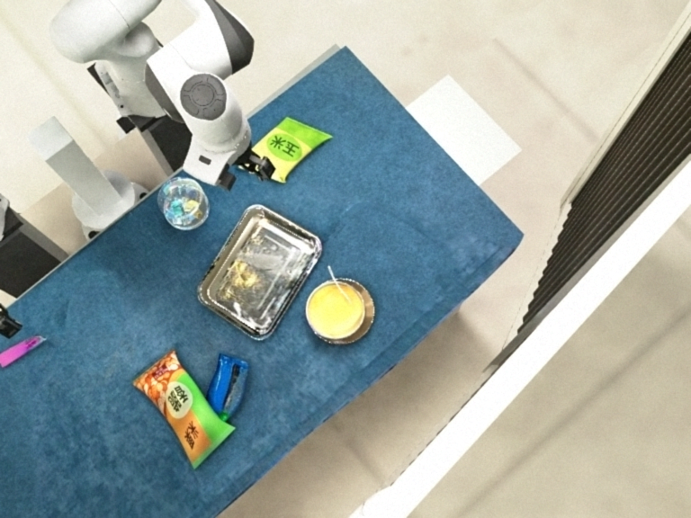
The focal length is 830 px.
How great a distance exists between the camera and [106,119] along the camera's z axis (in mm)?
2701

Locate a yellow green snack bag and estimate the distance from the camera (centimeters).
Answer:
(278,142), 184.7 centimeters

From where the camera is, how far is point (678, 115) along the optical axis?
1.32 m

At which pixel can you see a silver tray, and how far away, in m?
(268, 263), 1.802 m

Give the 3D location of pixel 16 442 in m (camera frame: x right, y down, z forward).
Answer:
(-0.678, 0.377, 1.713)

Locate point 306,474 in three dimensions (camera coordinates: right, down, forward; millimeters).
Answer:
(-112, 617, 2378)

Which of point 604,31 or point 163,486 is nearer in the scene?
point 163,486

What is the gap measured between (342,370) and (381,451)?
0.74m

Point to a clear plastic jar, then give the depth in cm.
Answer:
[185,209], 177.0 cm

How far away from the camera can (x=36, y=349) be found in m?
1.76

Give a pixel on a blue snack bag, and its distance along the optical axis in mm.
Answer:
(232, 380), 1705 mm

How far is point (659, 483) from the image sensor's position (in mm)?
2346

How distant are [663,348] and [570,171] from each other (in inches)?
23.92

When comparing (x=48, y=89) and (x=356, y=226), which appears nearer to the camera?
(x=356, y=226)

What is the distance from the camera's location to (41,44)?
2783 mm

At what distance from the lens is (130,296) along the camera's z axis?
1792 mm

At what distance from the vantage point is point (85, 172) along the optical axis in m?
2.00

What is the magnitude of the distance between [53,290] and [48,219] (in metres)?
0.67

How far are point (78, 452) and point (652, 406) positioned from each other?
159.8cm

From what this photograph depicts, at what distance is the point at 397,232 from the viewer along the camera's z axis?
181.5 cm

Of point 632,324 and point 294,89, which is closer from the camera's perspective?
point 294,89
